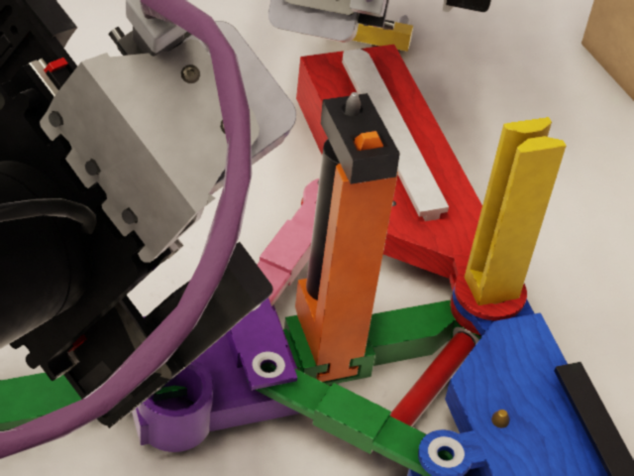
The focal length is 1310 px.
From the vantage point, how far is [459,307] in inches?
25.21

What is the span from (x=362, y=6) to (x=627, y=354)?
0.740ft

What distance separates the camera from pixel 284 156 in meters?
0.74

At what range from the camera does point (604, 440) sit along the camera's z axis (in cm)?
57.1

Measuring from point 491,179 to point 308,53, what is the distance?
24.5cm

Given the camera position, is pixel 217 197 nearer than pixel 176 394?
No

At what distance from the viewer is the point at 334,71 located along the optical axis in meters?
0.74

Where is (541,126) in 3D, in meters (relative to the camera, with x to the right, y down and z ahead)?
(0.098, -0.049, 0.572)

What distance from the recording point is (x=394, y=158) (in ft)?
1.72

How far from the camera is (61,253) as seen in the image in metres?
0.43

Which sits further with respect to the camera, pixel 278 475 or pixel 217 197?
pixel 217 197

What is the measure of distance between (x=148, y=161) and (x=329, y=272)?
7.28 inches

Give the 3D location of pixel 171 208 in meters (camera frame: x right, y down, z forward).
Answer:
(-0.045, -0.009, 0.404)

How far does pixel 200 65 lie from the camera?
1.311ft

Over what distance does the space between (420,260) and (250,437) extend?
0.425 ft

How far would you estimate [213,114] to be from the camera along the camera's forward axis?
39.8 cm

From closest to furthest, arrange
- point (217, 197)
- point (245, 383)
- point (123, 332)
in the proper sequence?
point (123, 332) < point (245, 383) < point (217, 197)

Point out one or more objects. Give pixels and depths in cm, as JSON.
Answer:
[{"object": "green link", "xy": [397, 446], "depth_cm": 58.1}, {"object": "cap", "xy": [373, 164], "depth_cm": 52.3}, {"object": "orange rectangular post", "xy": [357, 251], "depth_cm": 56.4}, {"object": "yellow slotted post", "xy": [498, 277], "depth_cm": 62.1}]
